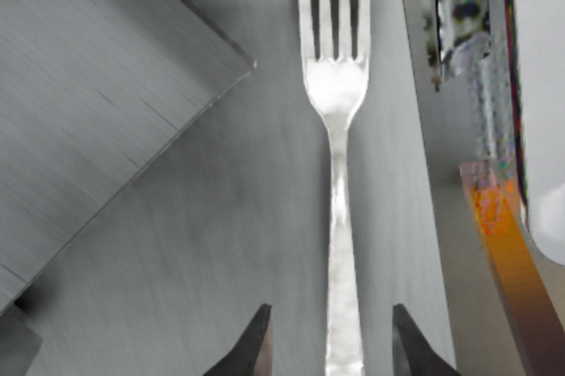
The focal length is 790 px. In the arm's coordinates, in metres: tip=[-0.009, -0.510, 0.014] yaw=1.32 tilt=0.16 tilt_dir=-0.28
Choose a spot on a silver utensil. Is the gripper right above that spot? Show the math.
Silver utensil: pixel (330, 92)
Spot straight below the gripper: (334, 188)
Offset right in the picture ≈ -0.001 m
Offset up in the picture ≈ 0.034 m
Picture right, in the arm's axes = (cos(yaw), sin(yaw)) = (cos(1.32), sin(1.32)) = (0.248, 0.969)
Picture up, in the arm's axes = (-sin(yaw), cos(yaw)) = (-0.969, 0.248)
Move = offset right * picture right + offset up * picture up = -0.001 * (0.248, 0.969) + 0.034 * (-0.969, 0.248) = (-0.033, 0.007) m
Goal = tip + move = (-0.009, -0.510) + (-0.033, 0.007) = (-0.042, -0.503) m
Length of the move = sqrt((-0.033)^2 + 0.007^2) = 0.034 m
Lined up (within 0.02 m)? 0.034 >= 0.02, so no
